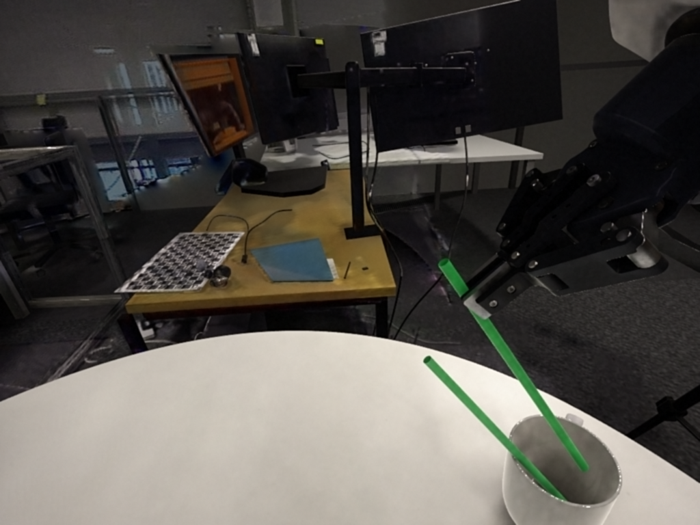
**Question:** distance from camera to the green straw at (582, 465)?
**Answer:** ~32.4 cm

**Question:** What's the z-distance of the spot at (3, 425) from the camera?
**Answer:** ~52.4 cm

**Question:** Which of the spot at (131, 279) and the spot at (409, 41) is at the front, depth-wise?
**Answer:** the spot at (131, 279)

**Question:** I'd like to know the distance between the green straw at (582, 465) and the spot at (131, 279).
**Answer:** ~93.3 cm

